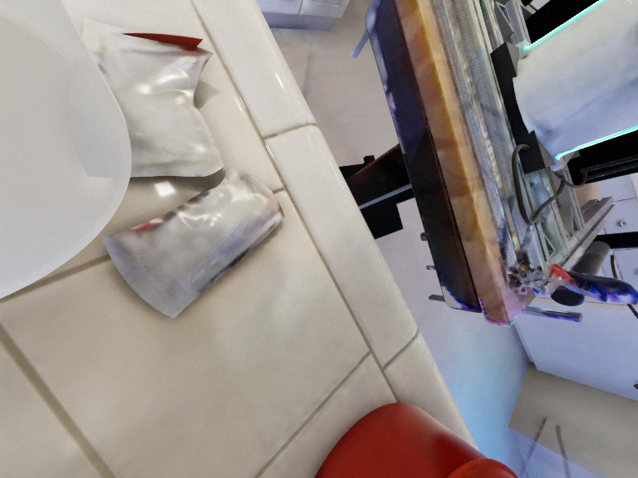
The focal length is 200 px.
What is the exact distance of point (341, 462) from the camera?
9.5cm

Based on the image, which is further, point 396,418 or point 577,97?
point 577,97

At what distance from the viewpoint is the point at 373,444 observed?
0.097 metres

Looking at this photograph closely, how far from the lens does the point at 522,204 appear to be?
0.223 meters

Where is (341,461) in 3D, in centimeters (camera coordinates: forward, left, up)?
(9.5, -1.1, -10.8)

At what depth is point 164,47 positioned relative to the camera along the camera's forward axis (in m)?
0.085

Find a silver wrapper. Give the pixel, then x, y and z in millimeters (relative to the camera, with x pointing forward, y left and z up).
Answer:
(163, 79), at (85, 67, 69)

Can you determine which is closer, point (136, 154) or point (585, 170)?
point (136, 154)

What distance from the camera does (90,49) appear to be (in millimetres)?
78

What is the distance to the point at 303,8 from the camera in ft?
3.791

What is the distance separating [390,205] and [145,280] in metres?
1.138

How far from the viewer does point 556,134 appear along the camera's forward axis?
248mm

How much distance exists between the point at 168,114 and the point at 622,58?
1.300ft

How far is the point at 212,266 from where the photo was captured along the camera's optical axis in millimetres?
86

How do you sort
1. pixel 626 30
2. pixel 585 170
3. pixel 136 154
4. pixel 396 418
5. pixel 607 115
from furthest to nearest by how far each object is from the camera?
pixel 585 170, pixel 607 115, pixel 626 30, pixel 396 418, pixel 136 154

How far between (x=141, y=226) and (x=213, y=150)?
0.042 meters

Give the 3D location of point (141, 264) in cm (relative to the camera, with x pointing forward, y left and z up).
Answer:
(7.3, 6.6, -0.9)
